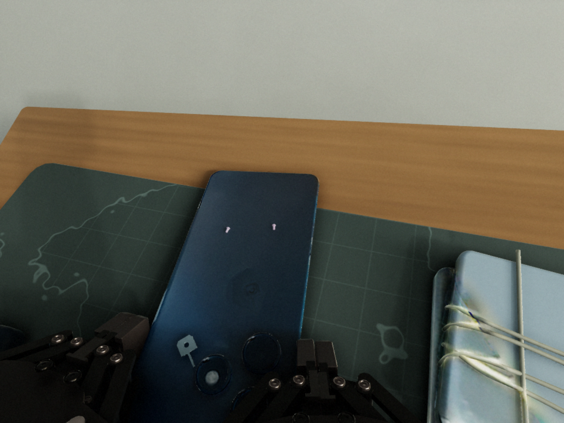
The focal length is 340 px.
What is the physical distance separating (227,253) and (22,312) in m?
0.134

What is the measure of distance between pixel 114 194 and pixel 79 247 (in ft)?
0.149

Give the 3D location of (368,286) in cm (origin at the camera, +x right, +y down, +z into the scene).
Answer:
(4.9, 4.3, 19.5)

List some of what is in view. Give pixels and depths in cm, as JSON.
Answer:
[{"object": "silver sim pin", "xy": [180, 345], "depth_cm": 17.1}]

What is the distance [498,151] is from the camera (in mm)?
239

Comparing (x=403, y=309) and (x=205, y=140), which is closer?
(x=403, y=309)

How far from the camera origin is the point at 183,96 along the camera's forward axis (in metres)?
0.375

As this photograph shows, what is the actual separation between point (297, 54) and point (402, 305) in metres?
0.238

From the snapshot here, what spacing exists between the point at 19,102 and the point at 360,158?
0.432 m

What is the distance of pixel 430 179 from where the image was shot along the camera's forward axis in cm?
23.3

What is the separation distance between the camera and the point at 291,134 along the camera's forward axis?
0.272 meters

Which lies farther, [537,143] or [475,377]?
[537,143]

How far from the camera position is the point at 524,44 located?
10.83 inches

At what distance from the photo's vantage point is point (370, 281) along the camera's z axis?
19.6 cm

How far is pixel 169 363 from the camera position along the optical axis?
0.552ft

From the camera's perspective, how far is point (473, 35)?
10.83 inches

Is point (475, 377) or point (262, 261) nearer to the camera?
point (475, 377)

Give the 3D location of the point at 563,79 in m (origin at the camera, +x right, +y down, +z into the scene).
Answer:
(0.242, -0.113, 0.294)
